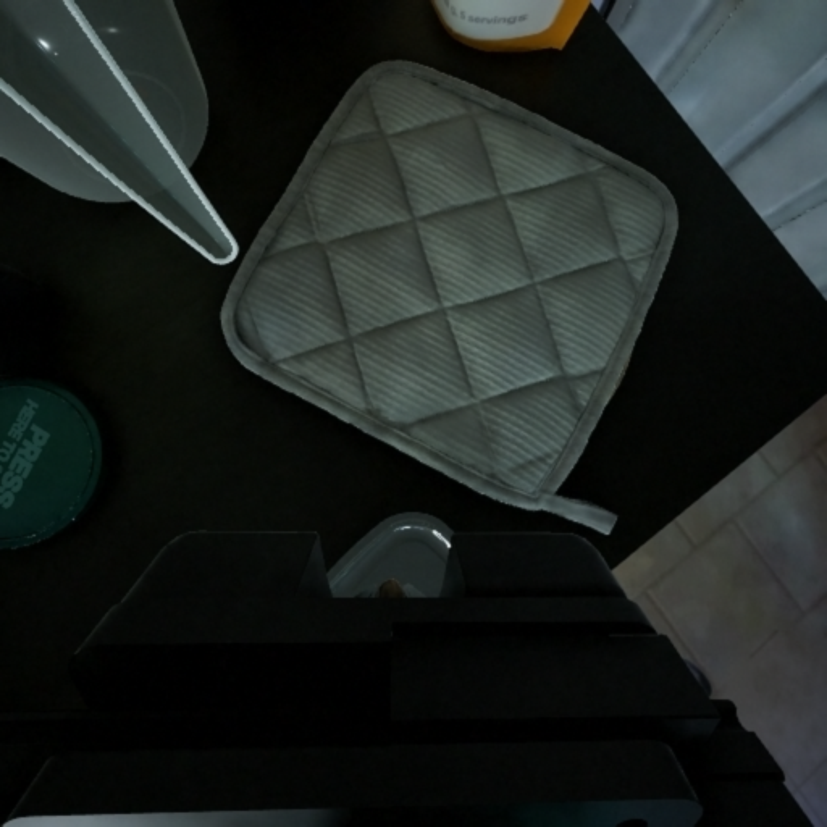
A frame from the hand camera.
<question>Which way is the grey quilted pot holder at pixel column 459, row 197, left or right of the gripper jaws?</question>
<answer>Right.</answer>
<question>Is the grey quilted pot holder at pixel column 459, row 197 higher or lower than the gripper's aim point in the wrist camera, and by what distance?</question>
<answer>Up by 0.152 metres.</answer>
